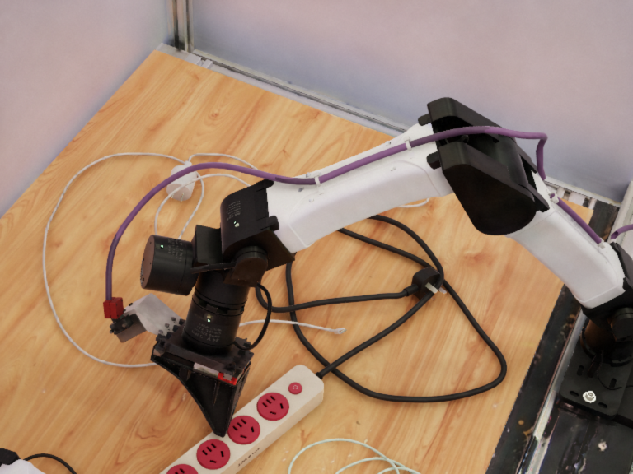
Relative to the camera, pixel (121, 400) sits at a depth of 1.26 meters.
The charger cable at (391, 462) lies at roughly 1.21 meters from the camera.
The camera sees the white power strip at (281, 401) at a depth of 1.23 meters.
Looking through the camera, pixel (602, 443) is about 1.25 meters away.
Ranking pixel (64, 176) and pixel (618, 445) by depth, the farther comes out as pixel (64, 176).
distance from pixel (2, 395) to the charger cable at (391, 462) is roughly 0.46 meters
